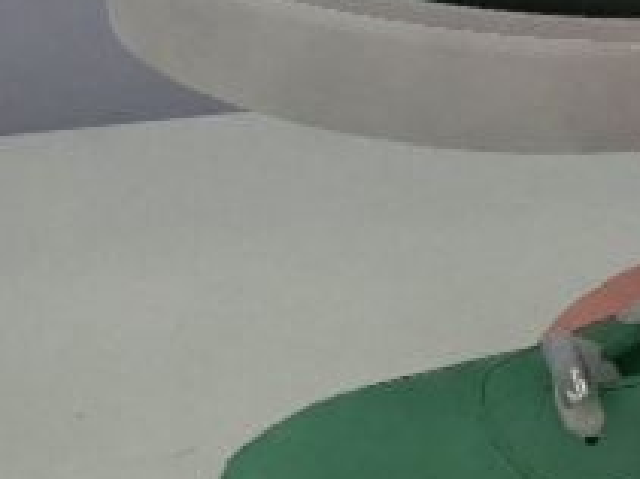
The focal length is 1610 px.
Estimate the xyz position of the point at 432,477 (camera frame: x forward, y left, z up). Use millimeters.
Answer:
(354, -25, -53)

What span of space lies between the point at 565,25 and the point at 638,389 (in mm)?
128

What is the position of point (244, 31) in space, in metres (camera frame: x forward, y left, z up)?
(0.253, 0.012, 0.032)

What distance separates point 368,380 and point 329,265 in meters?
0.088

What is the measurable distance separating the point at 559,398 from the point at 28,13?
615 mm

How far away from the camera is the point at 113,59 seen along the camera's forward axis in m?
0.931

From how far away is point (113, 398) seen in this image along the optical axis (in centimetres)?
74.0

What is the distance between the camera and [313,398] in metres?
0.734

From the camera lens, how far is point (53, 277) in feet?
2.664

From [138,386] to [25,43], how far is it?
25.9cm

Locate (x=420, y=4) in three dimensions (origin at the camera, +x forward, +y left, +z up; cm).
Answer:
(24.2, -1.5, 3.5)

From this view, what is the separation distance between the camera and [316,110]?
0.257 meters

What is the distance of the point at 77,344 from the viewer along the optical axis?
0.771 metres

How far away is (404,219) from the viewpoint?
838 mm

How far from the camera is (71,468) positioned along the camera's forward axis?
70.6cm

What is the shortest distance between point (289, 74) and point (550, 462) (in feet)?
0.434

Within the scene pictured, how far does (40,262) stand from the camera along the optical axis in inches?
32.37
